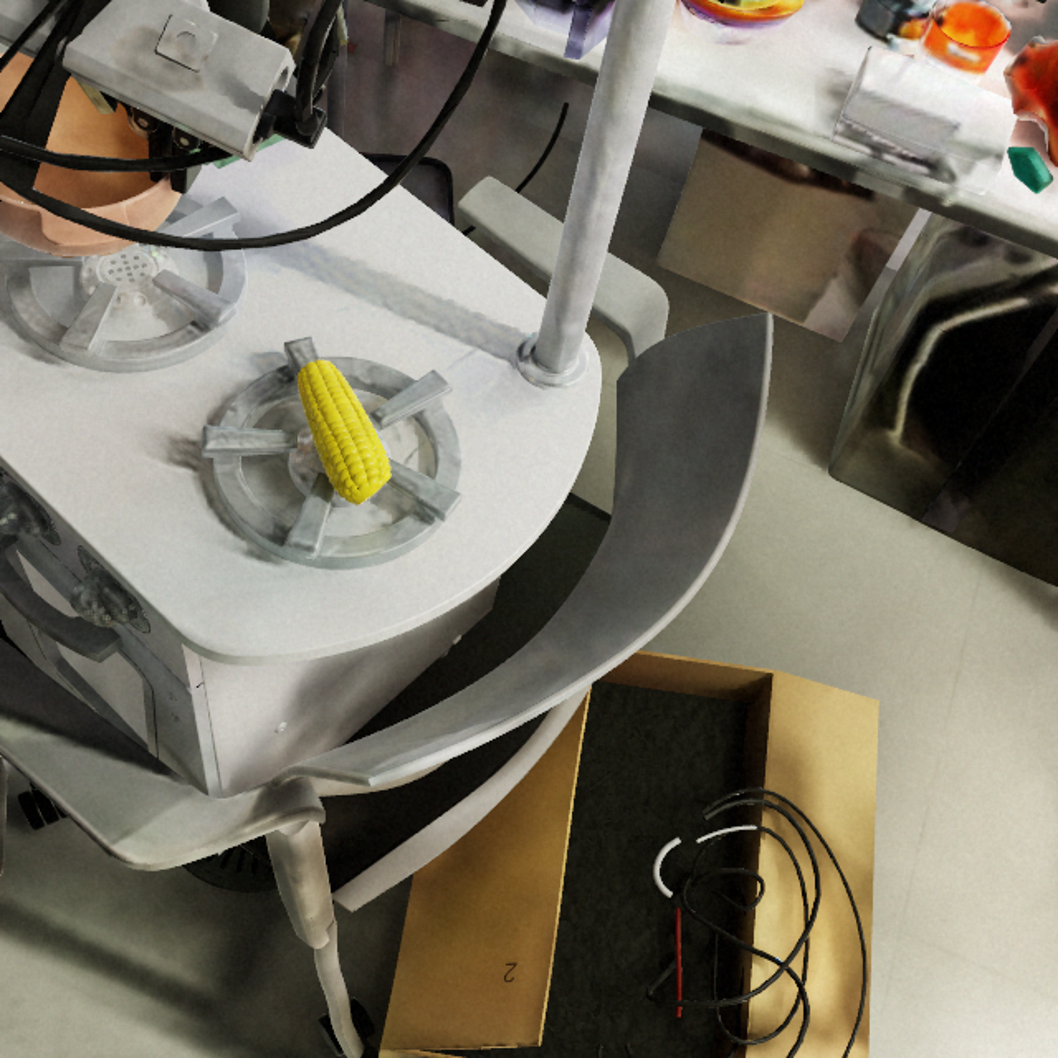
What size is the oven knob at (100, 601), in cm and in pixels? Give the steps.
Actual size: about 3.1 cm
Edge pixels: (82, 583), (123, 624)
Size in pixels = sqrt((123 - 82)^2 + (624 - 583)^2) = 58 px
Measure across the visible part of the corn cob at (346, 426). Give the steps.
Actual size: about 3.0 cm
Edge pixels: (314, 443), (367, 416)
Size in pixels = sqrt((367 - 314)^2 + (443 - 416)^2) = 59 px
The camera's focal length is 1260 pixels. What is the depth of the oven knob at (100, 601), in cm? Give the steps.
Depth = focal length * actual size / size in pixels = 1260 * 3.1 / 58 = 67.3 cm
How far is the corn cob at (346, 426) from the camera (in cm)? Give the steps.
Depth = focal length * actual size / size in pixels = 1260 * 3.0 / 59 = 64.1 cm
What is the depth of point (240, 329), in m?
0.72
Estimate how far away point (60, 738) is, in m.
0.82
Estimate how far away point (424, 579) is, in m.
0.65
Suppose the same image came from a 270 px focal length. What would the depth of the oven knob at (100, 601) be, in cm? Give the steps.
Depth = focal length * actual size / size in pixels = 270 * 3.1 / 58 = 14.4 cm
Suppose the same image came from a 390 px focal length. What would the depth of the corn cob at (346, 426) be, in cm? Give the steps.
Depth = focal length * actual size / size in pixels = 390 * 3.0 / 59 = 19.8 cm
